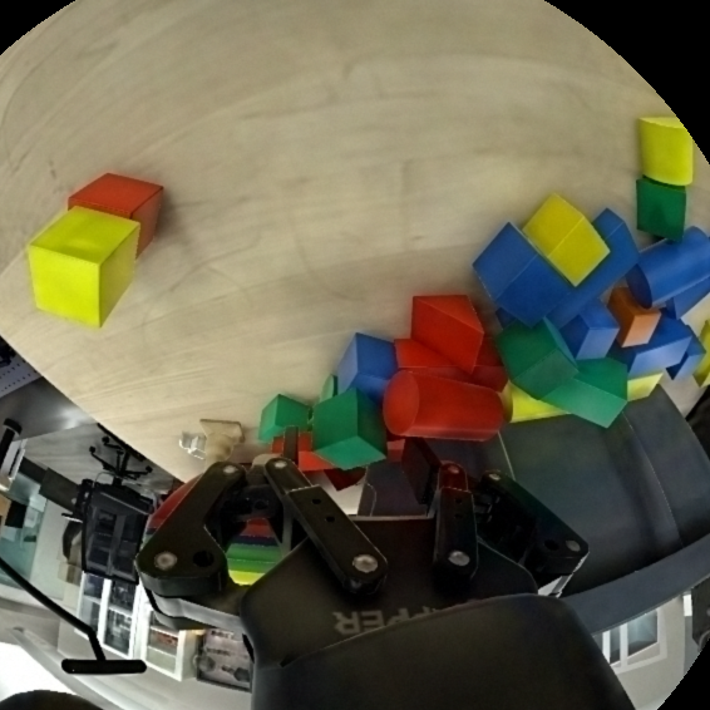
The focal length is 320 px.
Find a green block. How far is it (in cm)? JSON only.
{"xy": [334, 440], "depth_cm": 15.4}
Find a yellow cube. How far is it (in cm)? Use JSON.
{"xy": [94, 260], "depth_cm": 7.3}
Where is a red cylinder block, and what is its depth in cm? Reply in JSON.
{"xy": [415, 413], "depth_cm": 13.1}
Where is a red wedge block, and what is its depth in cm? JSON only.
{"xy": [459, 336], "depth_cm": 13.9}
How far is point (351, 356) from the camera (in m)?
0.168
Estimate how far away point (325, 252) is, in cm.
13.2
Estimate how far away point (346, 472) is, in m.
0.304
